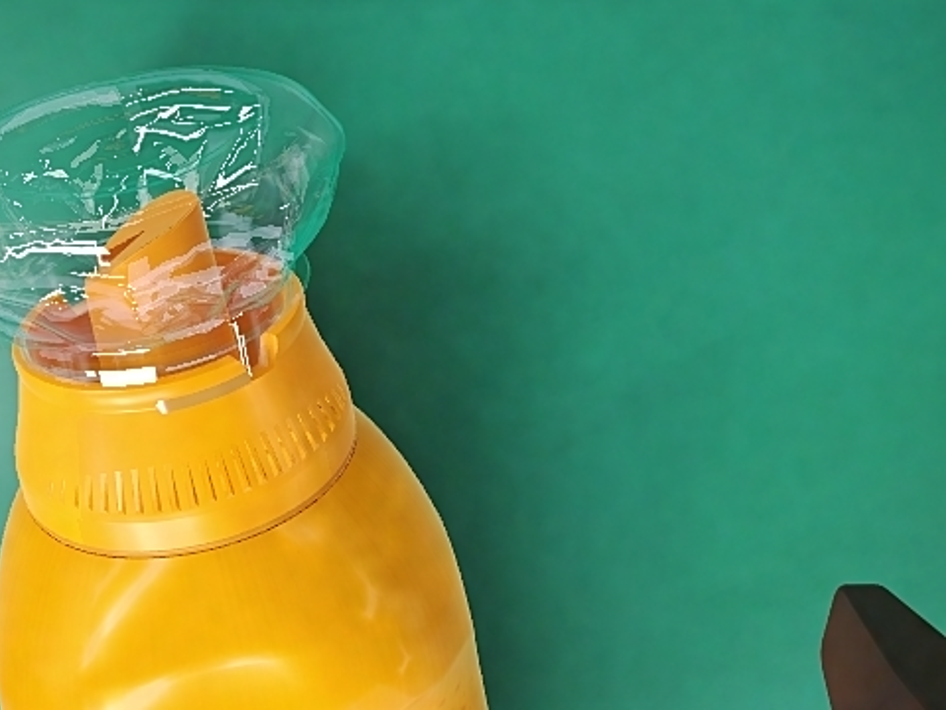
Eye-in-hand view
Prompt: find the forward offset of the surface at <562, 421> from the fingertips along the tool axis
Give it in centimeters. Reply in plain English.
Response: Counting only the direction the gripper points, the surface at <562, 421> is ahead of the jaw tips by 13.3 centimeters.

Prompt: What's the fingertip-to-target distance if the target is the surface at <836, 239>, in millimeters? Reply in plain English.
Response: From the fingertips, the distance to the surface at <836, 239> comes to 177 millimeters.

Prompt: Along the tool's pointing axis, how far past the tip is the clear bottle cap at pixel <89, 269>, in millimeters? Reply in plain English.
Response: For the fingertips to be even with the clear bottle cap at pixel <89, 269>, the arm must advance 58 millimeters.

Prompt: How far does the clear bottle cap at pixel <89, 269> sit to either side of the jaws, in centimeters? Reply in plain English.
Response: The arm's lateral step to align the jaws with the clear bottle cap at pixel <89, 269> is 3.7 centimeters to the left.

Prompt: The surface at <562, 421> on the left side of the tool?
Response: no

